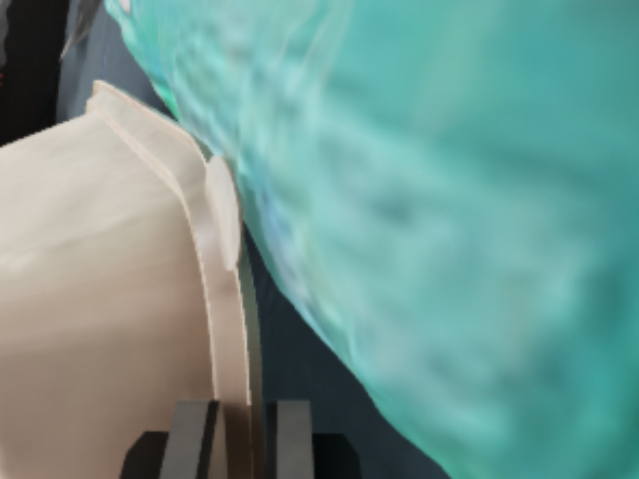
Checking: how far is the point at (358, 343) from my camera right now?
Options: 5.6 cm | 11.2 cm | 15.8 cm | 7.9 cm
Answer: 7.9 cm
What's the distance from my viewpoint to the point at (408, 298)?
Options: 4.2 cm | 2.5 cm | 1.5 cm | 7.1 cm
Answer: 7.1 cm
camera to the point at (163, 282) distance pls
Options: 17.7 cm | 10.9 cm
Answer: 10.9 cm
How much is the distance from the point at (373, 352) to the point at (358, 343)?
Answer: 0.3 cm
